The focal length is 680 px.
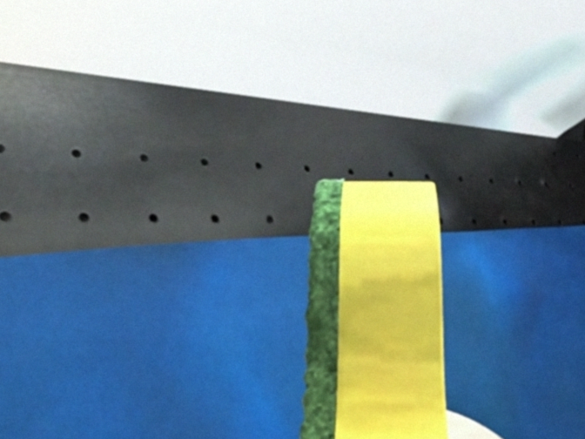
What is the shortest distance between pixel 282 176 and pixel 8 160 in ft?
0.427

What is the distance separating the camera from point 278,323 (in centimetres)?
31.3

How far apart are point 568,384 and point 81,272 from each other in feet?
0.952

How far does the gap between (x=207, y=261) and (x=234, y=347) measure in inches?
1.58

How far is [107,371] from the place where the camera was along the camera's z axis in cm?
26.6

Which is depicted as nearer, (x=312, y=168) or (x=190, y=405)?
(x=190, y=405)

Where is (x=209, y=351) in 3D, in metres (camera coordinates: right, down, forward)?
(-0.035, 0.056, 0.290)

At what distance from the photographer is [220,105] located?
13.85 inches

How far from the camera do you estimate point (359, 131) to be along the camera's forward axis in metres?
0.398

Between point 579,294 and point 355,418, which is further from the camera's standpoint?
point 579,294

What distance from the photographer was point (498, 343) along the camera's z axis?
382 millimetres

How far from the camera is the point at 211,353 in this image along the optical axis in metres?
0.290

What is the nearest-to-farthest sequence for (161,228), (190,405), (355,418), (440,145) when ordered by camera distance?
(355,418) → (190,405) → (161,228) → (440,145)

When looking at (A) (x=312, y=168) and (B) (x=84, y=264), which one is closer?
(B) (x=84, y=264)

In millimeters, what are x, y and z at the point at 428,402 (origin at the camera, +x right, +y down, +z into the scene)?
(28, 38, 138)

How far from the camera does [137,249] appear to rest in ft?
0.960

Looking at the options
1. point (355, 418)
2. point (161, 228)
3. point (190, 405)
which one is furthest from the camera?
point (161, 228)

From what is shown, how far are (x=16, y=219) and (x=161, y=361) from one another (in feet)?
0.262

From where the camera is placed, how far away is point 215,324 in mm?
297

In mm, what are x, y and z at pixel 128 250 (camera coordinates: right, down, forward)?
(-69, 13, 290)

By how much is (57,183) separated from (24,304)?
0.055 m

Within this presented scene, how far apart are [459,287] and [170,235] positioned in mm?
172

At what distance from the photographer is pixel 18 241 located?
27.2cm
